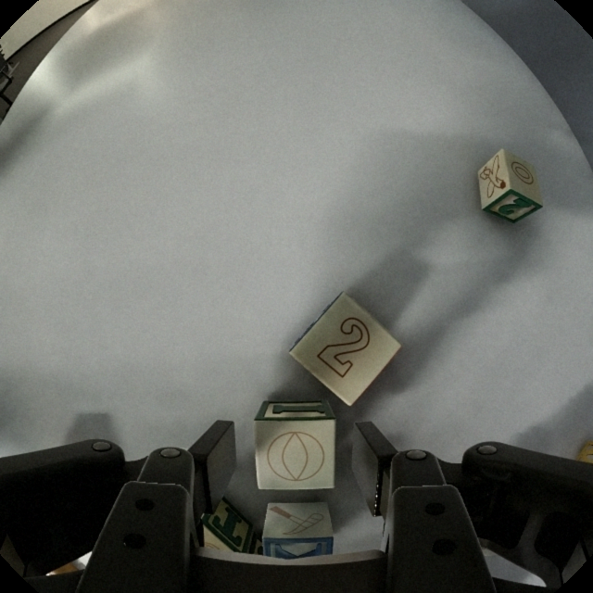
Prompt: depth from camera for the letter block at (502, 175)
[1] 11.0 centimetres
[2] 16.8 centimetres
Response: [1] 11.0 centimetres

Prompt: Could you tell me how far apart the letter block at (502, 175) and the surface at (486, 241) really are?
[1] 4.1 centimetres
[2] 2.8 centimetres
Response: [1] 4.1 centimetres

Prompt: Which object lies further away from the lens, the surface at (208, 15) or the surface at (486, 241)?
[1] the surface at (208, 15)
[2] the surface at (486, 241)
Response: [1] the surface at (208, 15)

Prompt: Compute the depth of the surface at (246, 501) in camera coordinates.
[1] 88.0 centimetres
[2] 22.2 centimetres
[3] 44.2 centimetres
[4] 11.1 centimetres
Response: [4] 11.1 centimetres

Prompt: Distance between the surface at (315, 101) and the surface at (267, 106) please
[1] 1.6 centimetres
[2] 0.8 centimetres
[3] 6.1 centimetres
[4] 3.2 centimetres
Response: [4] 3.2 centimetres

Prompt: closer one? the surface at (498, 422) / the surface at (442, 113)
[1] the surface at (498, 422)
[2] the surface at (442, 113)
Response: [1] the surface at (498, 422)

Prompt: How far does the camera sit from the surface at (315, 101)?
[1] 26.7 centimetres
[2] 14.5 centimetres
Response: [2] 14.5 centimetres

